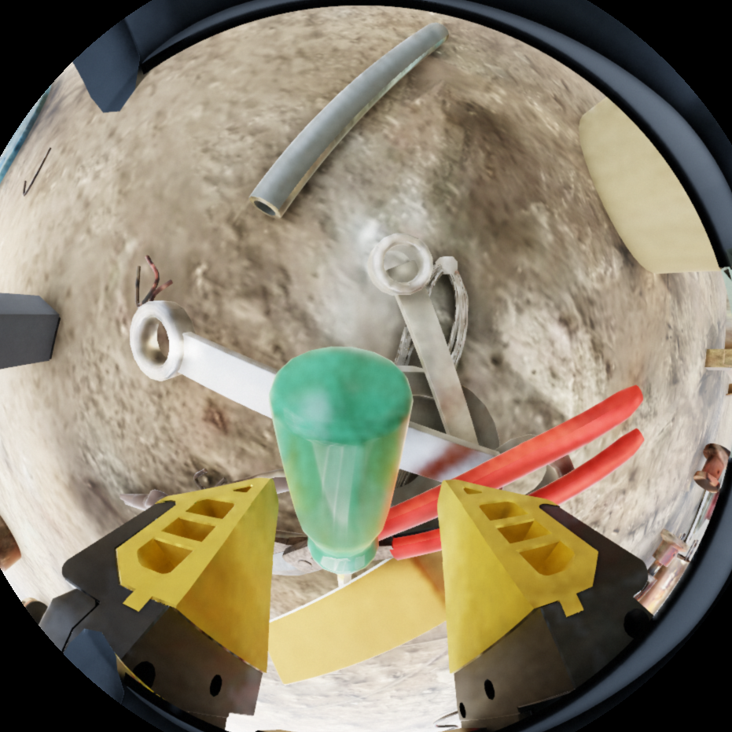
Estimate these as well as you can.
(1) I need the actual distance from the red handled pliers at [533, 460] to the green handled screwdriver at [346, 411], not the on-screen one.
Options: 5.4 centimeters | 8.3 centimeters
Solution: 8.3 centimeters
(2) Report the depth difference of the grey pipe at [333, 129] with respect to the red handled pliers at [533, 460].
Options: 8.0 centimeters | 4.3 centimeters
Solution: 4.3 centimeters
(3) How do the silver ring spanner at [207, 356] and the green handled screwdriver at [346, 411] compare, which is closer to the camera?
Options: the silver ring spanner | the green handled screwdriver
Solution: the green handled screwdriver
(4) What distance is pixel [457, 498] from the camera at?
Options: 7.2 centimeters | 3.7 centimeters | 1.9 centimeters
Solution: 7.2 centimeters
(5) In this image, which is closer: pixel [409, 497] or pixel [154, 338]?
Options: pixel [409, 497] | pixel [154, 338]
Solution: pixel [154, 338]
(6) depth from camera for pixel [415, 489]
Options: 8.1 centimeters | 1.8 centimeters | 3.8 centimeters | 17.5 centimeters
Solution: 17.5 centimeters
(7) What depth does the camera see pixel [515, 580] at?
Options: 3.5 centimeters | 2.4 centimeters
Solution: 3.5 centimeters
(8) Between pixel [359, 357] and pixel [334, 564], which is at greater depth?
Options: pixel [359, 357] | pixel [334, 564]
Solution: pixel [334, 564]
